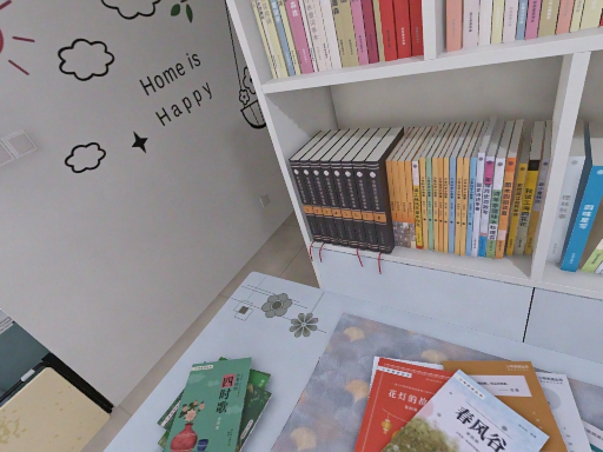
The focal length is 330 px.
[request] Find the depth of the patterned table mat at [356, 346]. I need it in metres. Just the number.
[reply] 0.819
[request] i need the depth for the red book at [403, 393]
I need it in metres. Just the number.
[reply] 0.686
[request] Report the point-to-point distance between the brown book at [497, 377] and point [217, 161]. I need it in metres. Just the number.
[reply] 1.846
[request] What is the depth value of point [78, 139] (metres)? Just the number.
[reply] 1.437
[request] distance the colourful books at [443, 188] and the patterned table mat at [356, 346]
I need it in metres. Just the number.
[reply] 0.435
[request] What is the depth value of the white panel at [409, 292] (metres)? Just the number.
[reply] 0.813
